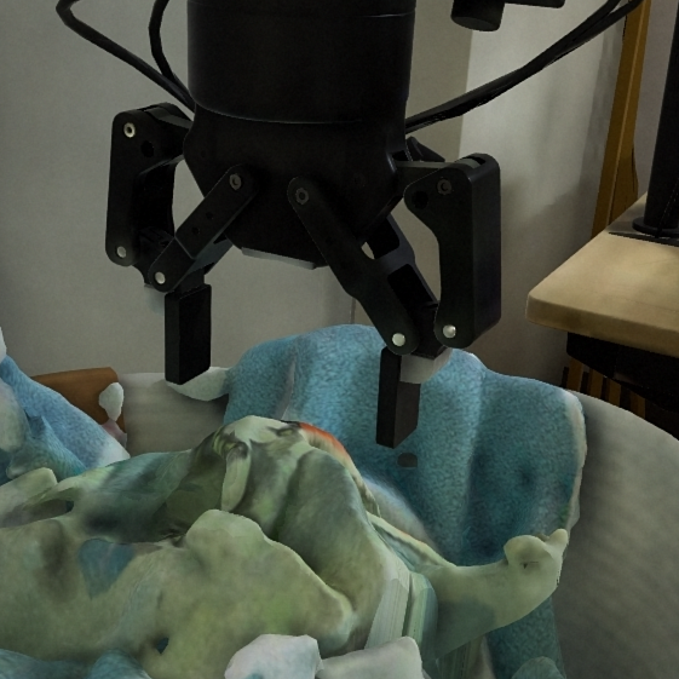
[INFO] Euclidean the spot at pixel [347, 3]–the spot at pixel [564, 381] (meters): 2.00
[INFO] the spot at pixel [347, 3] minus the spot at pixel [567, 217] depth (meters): -1.68
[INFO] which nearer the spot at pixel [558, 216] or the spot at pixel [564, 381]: spot at pixel [558, 216]
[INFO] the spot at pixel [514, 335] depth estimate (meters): 1.90
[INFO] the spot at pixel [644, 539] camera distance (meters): 0.48
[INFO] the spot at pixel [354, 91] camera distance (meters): 0.33
